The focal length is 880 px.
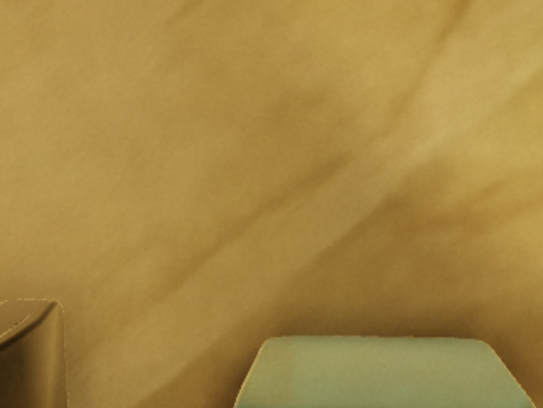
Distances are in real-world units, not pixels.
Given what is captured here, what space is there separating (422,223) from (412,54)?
2.4cm

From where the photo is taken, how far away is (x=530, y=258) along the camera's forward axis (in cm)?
12.4

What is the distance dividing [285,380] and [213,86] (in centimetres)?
4.3

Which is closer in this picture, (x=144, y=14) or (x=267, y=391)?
(x=267, y=391)

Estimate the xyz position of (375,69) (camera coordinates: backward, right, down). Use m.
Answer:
(-0.123, 0.015, -0.019)

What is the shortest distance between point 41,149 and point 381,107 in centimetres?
4.9

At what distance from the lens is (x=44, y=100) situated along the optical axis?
12.7cm

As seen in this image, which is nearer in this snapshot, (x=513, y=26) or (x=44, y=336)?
(x=44, y=336)

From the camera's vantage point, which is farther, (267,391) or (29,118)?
(29,118)

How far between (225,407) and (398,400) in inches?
1.52

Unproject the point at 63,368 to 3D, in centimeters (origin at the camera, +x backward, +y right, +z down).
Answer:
(-11.0, -2.5, 2.0)

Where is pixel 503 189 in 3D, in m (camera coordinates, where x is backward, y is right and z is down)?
(-0.123, 0.033, -0.002)

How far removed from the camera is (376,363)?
0.113 metres

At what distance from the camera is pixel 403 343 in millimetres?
123

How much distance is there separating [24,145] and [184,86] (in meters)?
0.024

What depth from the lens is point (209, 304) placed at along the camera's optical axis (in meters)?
0.128

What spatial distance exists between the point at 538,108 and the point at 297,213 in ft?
0.121

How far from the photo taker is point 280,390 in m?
0.102

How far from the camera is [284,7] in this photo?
123 mm

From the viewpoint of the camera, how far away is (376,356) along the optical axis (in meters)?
0.116

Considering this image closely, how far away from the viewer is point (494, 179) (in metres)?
0.123
